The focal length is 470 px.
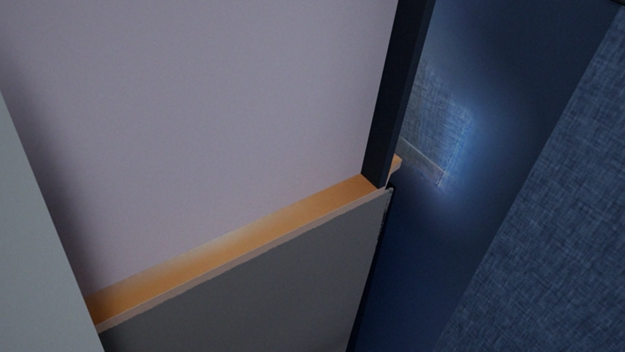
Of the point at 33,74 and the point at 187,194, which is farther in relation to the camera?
the point at 187,194

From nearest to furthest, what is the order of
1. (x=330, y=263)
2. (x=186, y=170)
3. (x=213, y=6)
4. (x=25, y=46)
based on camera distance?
(x=25, y=46), (x=213, y=6), (x=186, y=170), (x=330, y=263)

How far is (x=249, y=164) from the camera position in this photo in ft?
1.320

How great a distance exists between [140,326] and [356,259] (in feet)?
0.892

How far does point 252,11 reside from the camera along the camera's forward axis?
1.028 feet

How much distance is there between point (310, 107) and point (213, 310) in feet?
0.703

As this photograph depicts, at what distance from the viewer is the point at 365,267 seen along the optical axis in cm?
61.6

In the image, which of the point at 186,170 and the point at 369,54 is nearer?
the point at 186,170

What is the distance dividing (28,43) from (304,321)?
0.457m

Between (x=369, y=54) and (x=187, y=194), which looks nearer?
(x=187, y=194)

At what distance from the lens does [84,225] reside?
0.336 metres

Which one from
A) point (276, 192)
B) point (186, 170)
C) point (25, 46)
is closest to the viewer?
point (25, 46)

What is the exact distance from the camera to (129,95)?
29.6 cm

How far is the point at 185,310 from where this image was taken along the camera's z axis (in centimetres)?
42.4

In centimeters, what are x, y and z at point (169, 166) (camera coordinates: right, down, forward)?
(-10.6, -0.7, 35.1)

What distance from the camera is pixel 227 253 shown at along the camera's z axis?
0.425 metres

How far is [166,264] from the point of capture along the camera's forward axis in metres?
0.410

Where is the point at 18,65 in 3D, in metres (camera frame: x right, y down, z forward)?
(-0.154, -0.058, 0.247)

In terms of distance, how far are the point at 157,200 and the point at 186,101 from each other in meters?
0.086

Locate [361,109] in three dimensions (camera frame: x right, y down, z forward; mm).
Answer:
(46, -64, 452)

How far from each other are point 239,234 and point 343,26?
0.680 ft

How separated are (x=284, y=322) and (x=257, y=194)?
8.14 inches

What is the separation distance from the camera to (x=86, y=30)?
0.257m
